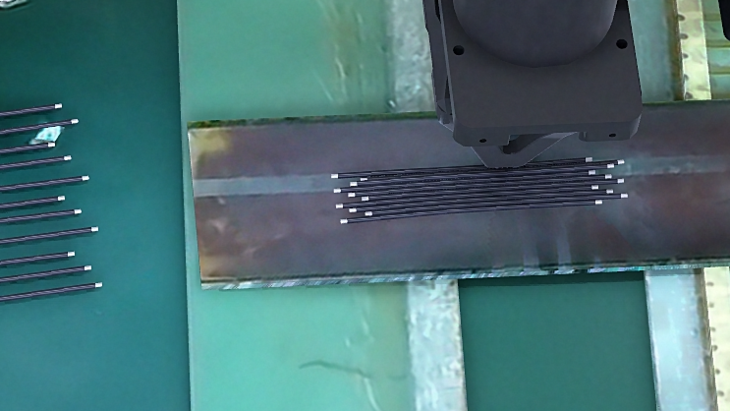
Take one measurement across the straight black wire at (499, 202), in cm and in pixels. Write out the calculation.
Actual size ≈ 9.7 cm
Edges: (364, 212), (626, 194)
Apparent size = sqrt((626 - 364)^2 + (212 - 194)^2) = 263 px
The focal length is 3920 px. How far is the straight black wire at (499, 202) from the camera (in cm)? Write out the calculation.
Depth = focal length * actual size / apparent size = 3920 * 9.7 / 263 = 144.6 cm
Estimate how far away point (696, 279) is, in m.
1.446
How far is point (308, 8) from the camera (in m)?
1.487
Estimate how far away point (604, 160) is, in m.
1.457
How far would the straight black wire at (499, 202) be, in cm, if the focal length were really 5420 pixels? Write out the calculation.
Depth = focal length * actual size / apparent size = 5420 * 9.7 / 263 = 199.9 cm
